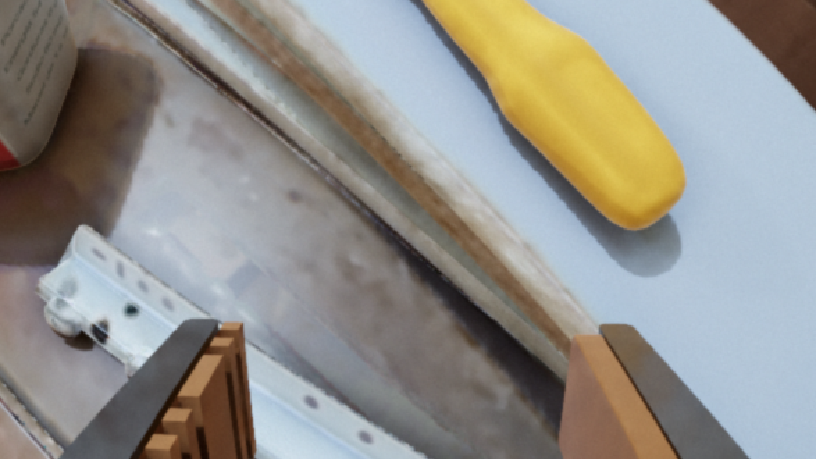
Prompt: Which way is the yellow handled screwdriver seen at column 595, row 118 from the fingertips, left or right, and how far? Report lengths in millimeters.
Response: Should be 36 mm to the right.

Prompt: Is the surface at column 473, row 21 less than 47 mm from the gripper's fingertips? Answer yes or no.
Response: No.

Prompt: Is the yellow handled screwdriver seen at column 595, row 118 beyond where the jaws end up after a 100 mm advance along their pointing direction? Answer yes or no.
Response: No.

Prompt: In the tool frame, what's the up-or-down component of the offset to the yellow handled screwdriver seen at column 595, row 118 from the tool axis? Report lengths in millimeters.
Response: Shift 24 mm up to line up.

